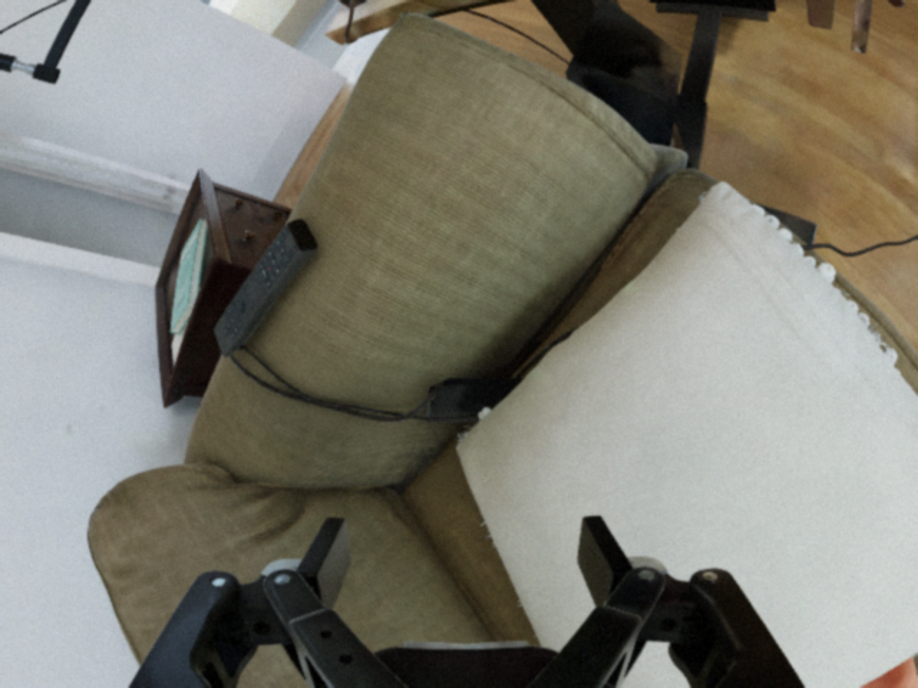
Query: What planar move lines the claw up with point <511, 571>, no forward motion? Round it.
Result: 5 cm to the right, 17 cm down.
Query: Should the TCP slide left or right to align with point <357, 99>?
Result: Left.
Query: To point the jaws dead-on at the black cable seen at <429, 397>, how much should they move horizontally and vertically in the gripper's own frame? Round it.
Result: 3 cm to the left, 2 cm down.
